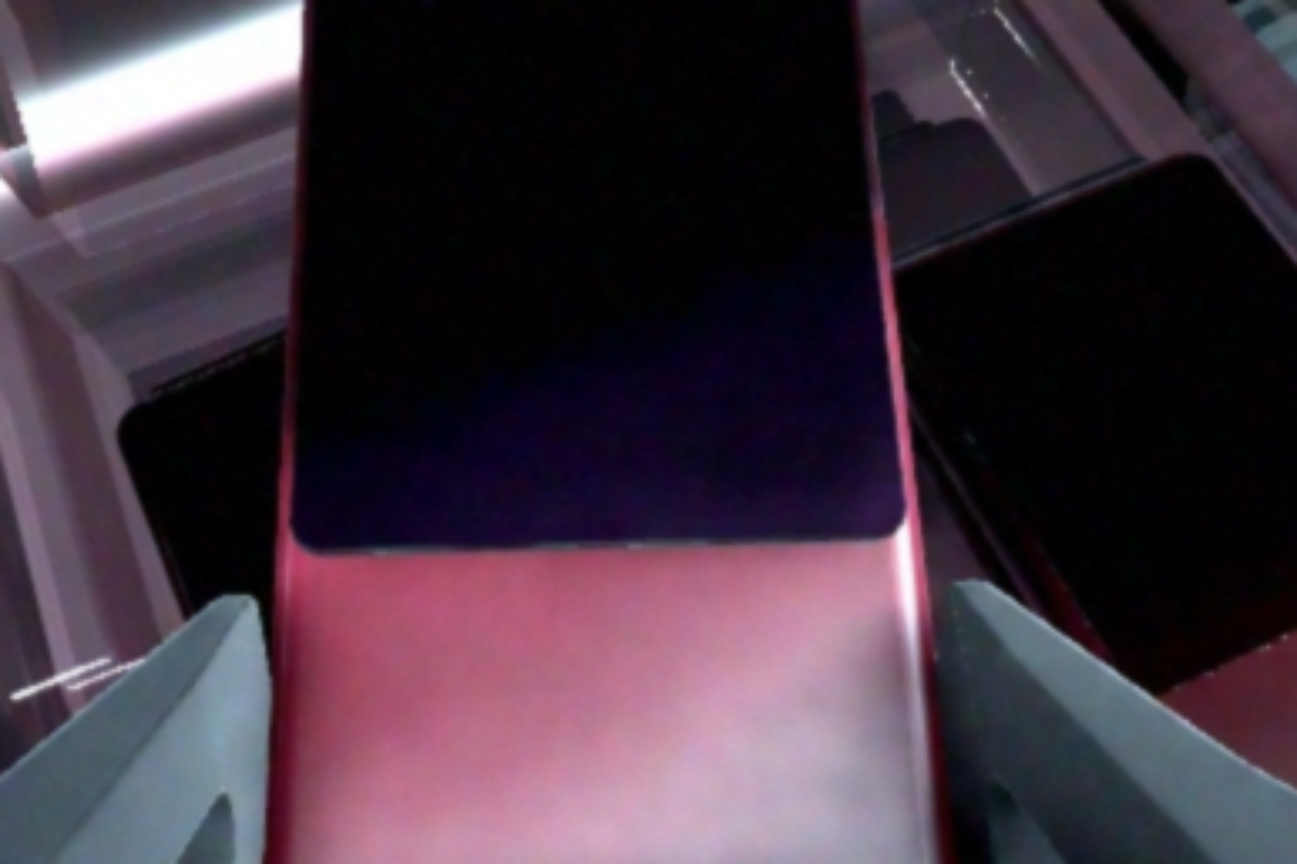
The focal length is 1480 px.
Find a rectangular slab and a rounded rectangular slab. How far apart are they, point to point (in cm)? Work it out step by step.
Rectangular slab: at (552, 146), depth ≈ 13.2 cm
Rounded rectangular slab: at (640, 791), depth ≈ 11.3 cm
Difference in the image plane ≈ 5.1 cm
Depth difference = 13.2 - 11.3 = 1.9 cm
Distance = √(difference in the image plane² + depth difference²) = √(5.1² + 1.9²) = 5.4 cm
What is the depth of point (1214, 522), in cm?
17.2
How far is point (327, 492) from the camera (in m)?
0.12
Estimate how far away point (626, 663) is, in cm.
11.6
